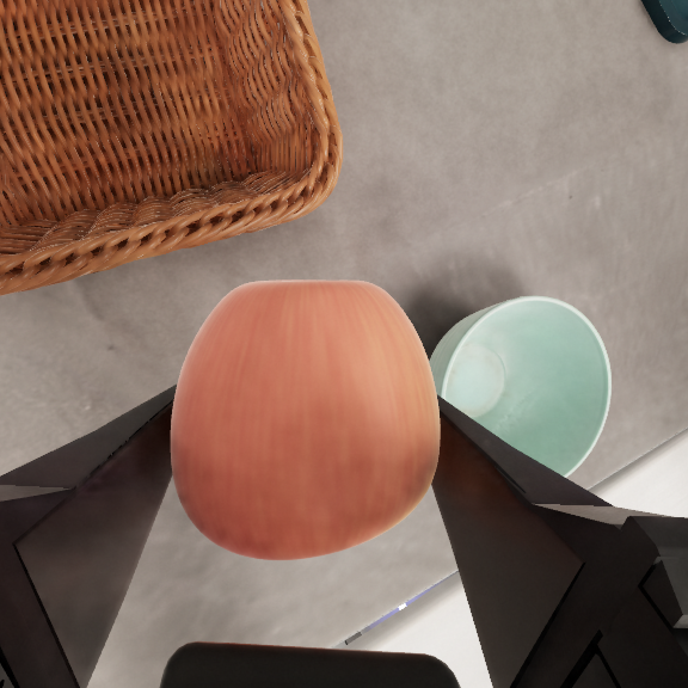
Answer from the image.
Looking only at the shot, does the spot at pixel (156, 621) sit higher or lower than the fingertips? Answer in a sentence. The spot at pixel (156, 621) is lower in the shot.
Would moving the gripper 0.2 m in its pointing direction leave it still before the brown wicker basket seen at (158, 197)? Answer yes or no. no
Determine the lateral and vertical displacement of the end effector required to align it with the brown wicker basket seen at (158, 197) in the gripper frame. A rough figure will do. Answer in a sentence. To aim the arm at the brown wicker basket seen at (158, 197), jog it 0.08 m left and 0.05 m up.
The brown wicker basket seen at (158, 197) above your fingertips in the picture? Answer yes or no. Yes.
